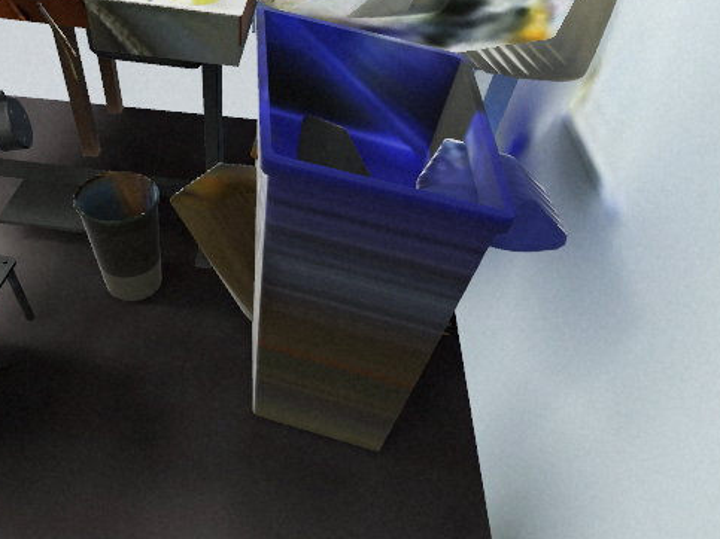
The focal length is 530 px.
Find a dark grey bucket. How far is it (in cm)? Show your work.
Pixel: (108, 206)
Edges: (115, 171), (119, 298)
Size in the image = √((119 − 115)² + (298 − 171)²) = 127 px
True size ≈ 35.0 cm
Distance = focal length × true size ÷ size in the image = 530 × 35.0 ÷ 127 = 146.1 cm
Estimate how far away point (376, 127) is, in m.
1.129
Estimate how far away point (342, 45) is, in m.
1.034
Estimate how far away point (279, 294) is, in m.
0.940
